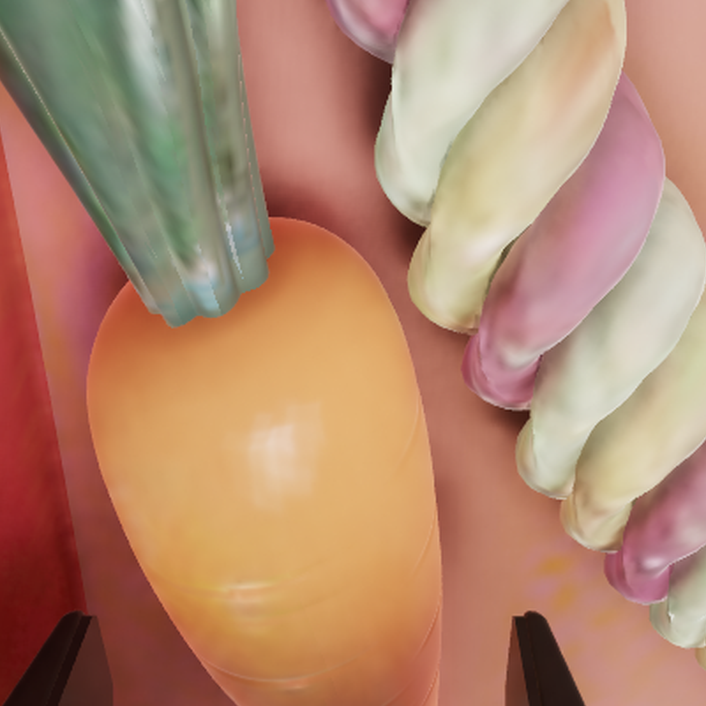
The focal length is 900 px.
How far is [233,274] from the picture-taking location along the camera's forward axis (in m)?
0.06

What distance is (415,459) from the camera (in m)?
0.07

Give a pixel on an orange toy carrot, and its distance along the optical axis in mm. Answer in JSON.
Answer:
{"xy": [315, 440], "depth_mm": 62}

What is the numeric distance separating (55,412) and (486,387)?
0.153 feet

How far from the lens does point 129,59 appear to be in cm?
4.9

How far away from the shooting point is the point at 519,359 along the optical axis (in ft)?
0.23

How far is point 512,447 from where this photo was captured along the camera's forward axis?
0.312ft

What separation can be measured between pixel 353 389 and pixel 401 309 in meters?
0.02

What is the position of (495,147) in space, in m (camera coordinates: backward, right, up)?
(-0.060, 0.009, 0.013)

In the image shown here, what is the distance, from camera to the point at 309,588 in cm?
6.8

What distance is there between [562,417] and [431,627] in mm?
26

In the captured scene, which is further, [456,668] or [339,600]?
[456,668]

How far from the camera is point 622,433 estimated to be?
0.250 feet

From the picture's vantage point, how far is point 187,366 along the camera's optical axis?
0.203ft

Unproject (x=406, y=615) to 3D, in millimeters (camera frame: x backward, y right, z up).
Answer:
(-78, 5, -23)

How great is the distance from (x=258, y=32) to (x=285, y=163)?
0.034 ft

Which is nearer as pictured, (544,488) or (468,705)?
(544,488)
